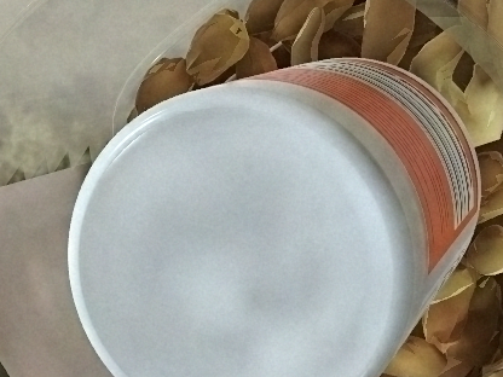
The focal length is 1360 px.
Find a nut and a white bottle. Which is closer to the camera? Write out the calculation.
Nut: at (493, 250), depth: about 28.1 cm
White bottle: at (244, 195), depth: about 18.8 cm
Depths: 18.8 < 28.1
Closer to the camera: white bottle
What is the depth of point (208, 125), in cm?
18.6
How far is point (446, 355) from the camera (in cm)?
30.2
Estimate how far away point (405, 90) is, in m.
0.232
